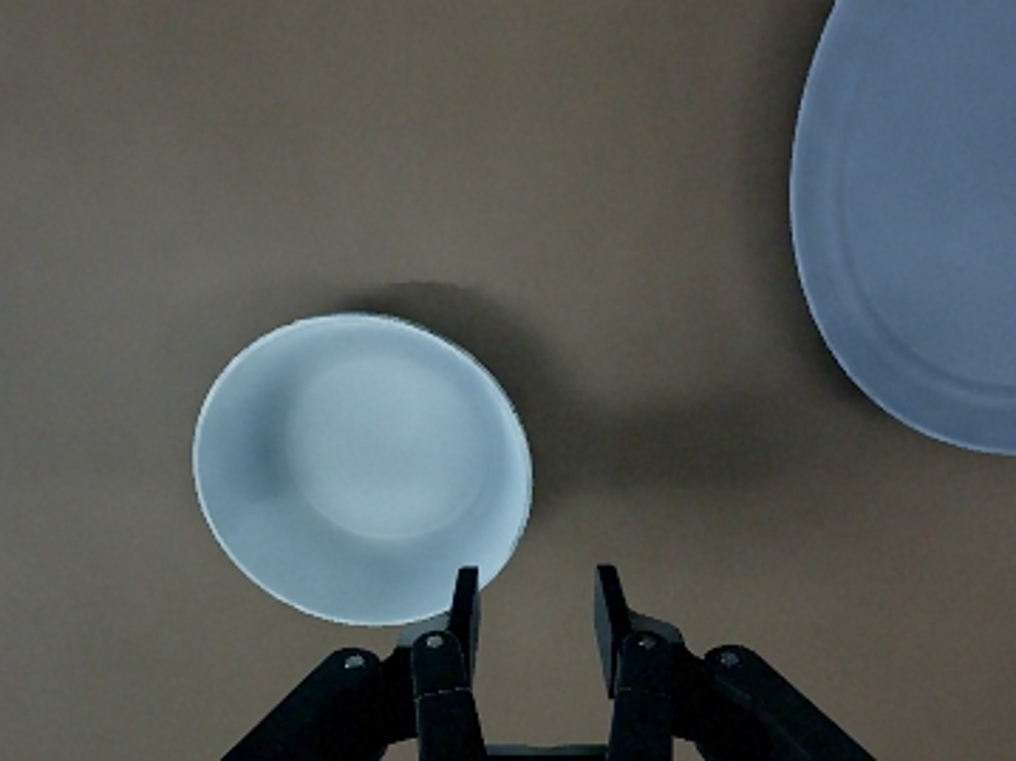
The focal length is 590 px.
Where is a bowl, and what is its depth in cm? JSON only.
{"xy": [406, 428], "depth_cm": 24.6}
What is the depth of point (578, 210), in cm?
22.4
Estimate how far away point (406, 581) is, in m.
0.250
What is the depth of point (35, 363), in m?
0.239
